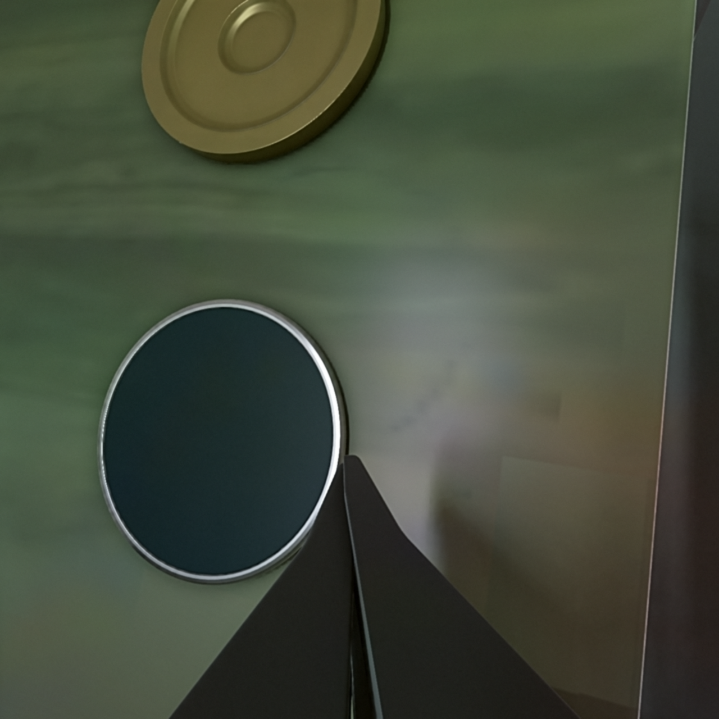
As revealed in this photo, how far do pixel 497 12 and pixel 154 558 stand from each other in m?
0.240

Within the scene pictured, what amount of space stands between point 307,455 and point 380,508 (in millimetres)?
97

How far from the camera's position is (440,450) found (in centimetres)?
16.8

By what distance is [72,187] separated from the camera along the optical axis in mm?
239

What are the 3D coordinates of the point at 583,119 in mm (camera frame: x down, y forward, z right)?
(-82, 171, 76)

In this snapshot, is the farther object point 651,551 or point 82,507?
point 82,507

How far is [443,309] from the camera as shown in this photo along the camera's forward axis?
17.5 cm

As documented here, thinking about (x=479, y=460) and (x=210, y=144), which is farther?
(x=210, y=144)

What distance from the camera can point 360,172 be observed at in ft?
0.634

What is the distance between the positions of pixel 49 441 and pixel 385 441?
0.151 meters

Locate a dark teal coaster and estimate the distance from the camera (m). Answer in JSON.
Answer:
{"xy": [194, 402], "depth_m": 0.194}

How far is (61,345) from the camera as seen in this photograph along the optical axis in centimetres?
22.6

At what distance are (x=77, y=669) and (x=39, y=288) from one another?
0.164 m

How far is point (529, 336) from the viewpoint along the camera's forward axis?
0.165 meters

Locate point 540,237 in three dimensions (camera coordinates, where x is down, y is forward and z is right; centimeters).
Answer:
(-4.1, 16.9, 6.1)

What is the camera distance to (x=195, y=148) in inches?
8.19

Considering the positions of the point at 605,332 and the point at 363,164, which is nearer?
the point at 605,332

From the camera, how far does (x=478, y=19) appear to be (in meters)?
0.188
